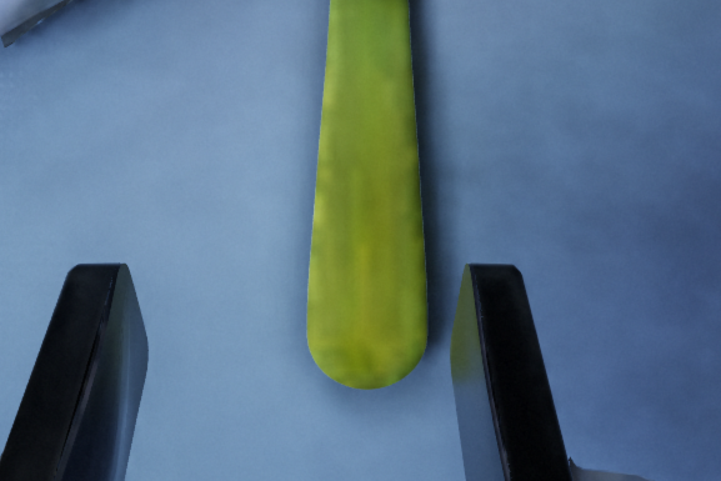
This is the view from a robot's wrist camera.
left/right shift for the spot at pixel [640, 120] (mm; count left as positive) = -65
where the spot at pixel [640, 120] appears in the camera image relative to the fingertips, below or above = above
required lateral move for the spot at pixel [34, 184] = left
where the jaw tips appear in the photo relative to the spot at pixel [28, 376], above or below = above
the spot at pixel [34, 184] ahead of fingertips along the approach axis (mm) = 44
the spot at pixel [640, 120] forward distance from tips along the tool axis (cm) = 4.9
